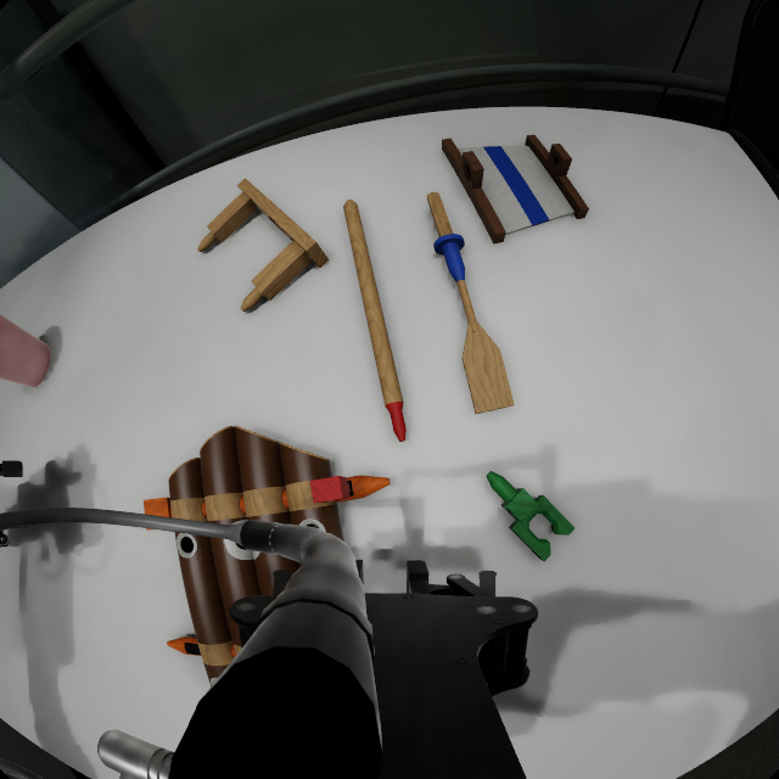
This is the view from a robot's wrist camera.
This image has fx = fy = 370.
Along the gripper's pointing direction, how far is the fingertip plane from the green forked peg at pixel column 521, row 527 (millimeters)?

~46 millimeters

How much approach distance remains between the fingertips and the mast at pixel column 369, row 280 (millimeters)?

~77 millimeters

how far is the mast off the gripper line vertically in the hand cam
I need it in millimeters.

174 millimeters up

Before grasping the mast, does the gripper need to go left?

Yep

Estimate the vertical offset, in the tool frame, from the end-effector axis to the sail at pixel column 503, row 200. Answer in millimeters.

257 millimeters up

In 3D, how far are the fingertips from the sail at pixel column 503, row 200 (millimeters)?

~288 millimeters

